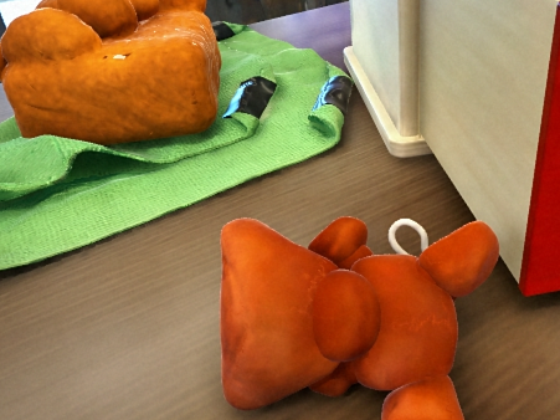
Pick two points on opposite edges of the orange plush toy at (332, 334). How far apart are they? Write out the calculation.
True size: about 5.9 cm
Endpoints: (219, 330), (458, 339)
Apparent size = sqrt((458 - 219)^2 + (339 - 330)^2) = 239 px
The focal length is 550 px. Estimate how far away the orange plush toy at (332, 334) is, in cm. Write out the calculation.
Depth = focal length * true size / apparent size = 550 * 5.9 / 239 = 13.6 cm
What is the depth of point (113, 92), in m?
0.251
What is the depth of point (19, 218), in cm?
23.4
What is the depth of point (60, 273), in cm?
20.3
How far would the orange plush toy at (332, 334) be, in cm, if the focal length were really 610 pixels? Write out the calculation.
Depth = focal length * true size / apparent size = 610 * 5.9 / 239 = 15.1 cm
